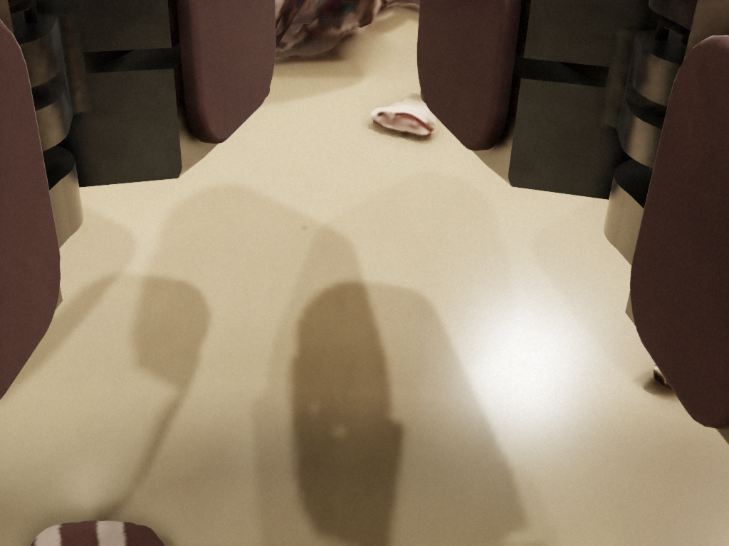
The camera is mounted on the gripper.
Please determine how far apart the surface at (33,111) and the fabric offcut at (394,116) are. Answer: It's about 13.4 centimeters.
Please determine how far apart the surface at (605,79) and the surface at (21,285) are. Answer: It's about 7.2 centimeters.
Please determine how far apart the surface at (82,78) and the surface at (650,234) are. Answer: It's about 6.9 centimeters.
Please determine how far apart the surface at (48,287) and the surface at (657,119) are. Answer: It's about 6.8 centimeters.
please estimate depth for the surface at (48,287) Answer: 7.9 centimeters.
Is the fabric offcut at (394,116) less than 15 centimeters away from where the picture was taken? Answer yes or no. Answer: no
